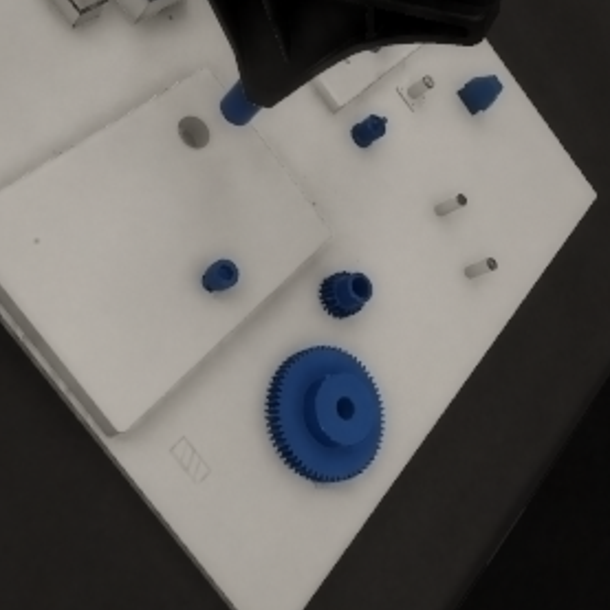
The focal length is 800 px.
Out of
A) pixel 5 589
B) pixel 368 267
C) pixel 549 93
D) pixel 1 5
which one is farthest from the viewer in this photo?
pixel 549 93

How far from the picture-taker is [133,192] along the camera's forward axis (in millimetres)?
343

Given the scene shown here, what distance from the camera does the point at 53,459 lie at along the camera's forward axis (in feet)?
1.043

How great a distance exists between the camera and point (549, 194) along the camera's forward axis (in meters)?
0.536

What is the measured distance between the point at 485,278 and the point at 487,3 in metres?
0.265

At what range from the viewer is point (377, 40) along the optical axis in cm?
25.6

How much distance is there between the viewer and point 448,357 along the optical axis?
445mm

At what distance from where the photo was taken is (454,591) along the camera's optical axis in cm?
41.6

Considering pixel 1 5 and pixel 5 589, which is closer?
pixel 5 589

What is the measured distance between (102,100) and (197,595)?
220 mm

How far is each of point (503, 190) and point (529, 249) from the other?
0.041 meters

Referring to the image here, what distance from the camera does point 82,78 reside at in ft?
1.172

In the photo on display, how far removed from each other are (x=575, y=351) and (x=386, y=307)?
0.159 metres

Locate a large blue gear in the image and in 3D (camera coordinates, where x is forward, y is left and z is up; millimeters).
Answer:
(318,419), at (362, -6, -49)

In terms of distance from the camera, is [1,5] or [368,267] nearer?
[1,5]

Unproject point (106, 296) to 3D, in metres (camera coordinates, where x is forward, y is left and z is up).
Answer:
(0.325, 0.081, 0.005)

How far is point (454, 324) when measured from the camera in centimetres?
45.4

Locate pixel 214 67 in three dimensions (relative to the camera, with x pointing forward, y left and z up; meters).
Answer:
(0.403, 0.047, 0.124)
